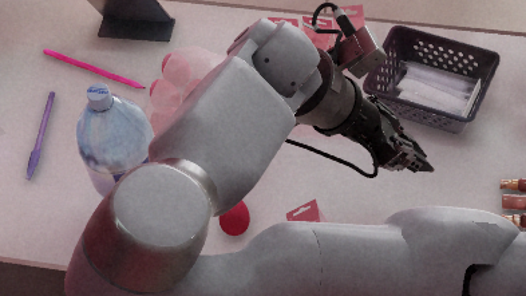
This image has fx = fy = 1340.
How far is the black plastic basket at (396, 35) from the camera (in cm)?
183.1
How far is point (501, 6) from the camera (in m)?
2.917
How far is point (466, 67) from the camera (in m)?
1.835
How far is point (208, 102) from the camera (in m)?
1.250
